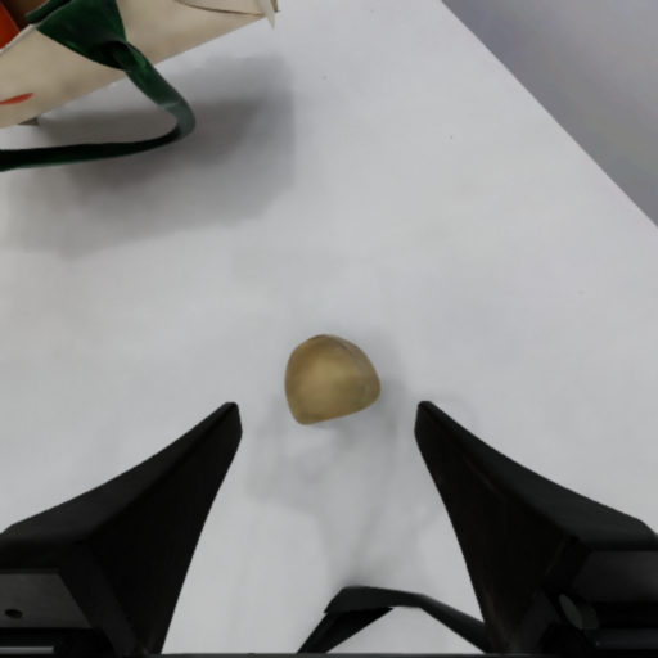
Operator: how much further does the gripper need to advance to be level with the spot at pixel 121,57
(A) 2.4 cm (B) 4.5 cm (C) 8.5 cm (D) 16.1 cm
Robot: B
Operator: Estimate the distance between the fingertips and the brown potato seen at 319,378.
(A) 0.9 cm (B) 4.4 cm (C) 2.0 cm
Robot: C
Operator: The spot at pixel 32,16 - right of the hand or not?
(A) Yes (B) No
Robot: B
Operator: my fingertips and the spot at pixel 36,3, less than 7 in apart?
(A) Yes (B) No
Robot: B
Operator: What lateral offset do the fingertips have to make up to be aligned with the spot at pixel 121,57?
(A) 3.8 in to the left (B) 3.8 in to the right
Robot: A
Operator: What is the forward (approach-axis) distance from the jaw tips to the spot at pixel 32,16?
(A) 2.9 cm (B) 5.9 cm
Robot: A
